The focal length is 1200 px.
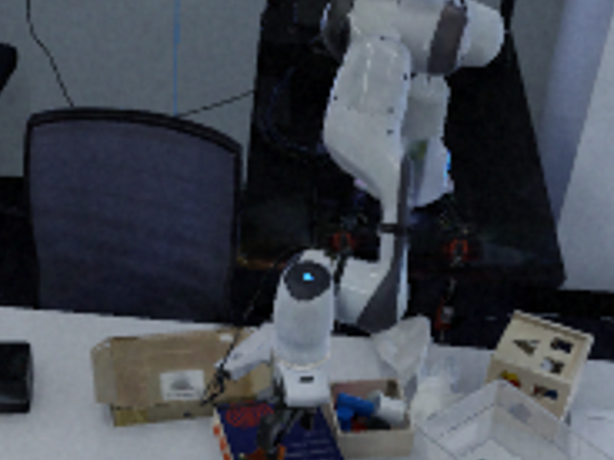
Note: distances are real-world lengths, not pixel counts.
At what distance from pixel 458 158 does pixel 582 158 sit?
2.791 feet

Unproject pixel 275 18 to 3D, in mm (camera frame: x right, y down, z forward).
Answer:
(-79, -484, 2831)

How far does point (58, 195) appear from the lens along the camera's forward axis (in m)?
2.443

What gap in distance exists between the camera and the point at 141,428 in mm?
2075

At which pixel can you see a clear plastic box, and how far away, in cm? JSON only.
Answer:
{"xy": [525, 435], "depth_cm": 207.2}

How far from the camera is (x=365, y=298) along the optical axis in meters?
1.765

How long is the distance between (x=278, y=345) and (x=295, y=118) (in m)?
0.987

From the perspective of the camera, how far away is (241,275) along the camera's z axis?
365.2cm

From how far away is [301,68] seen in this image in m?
2.786

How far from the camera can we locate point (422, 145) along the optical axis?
7.411 ft

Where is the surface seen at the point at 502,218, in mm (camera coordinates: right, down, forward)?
(372, -19, 2409)

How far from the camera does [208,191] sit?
2.432 m

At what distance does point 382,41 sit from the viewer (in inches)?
69.07
